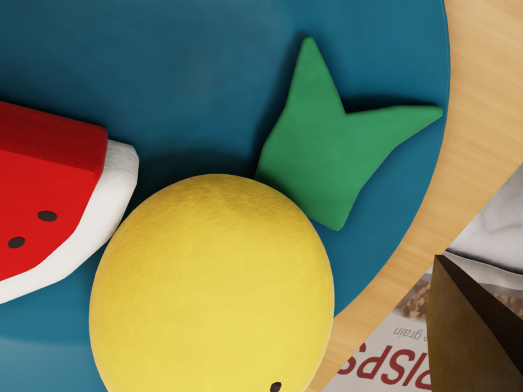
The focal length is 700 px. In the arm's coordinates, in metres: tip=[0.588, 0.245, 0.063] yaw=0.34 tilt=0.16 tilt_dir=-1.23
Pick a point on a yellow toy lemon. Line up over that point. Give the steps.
Yellow toy lemon: at (198, 283)
Spot straight below the gripper: (172, 26)
Error right in the image ≈ 0.008 m
Error up in the image ≈ -0.054 m
Image right, in the arm's axes = (cos(yaw), sin(yaw)) = (cos(0.34), sin(0.34)) = (0.943, 0.333)
Image up, in the arm's axes = (-sin(yaw), cos(yaw)) = (-0.333, 0.943)
Move = error right × image right + error up × image up = 0.008 × (0.943, 0.333) + (-0.054) × (-0.333, 0.943) = (0.026, -0.048) m
New position = tip + move = (0.588, 0.245) + (0.026, -0.048) = (0.614, 0.197) m
Distance to move = √(0.026² + (-0.048)²) = 0.055 m
Lined up before moving (within 0.02 m)? 0.055 ≥ 0.02, so no
